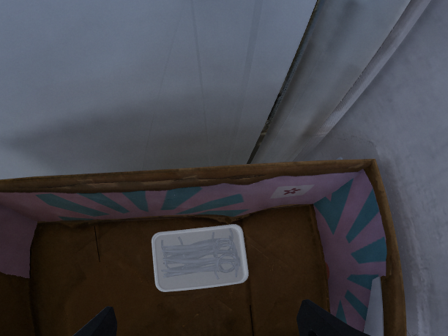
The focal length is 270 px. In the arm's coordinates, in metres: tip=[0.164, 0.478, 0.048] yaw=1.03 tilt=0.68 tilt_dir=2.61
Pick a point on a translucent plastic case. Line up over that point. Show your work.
Translucent plastic case: pixel (217, 263)
Spot straight below the gripper: (200, 294)
Offset right in the image ≈ 0.014 m
Offset up in the image ≈ 0.028 m
Image right, in the arm's axes = (cos(yaw), sin(yaw)) = (cos(1.03), sin(1.03)) = (0.515, 0.857)
Image up, in the arm's axes = (-sin(yaw), cos(yaw)) = (-0.857, 0.515)
Move = offset right · image right + offset up · image up = 0.014 · (0.515, 0.857) + 0.028 · (-0.857, 0.515) = (-0.017, 0.026) m
New position = tip + move = (0.164, 0.478) + (-0.017, 0.026) = (0.147, 0.504) m
Length of the move = √((-0.017)² + 0.026²) = 0.031 m
Lined up before the move (within 0.02 m)? 0.031 ≥ 0.02, so no
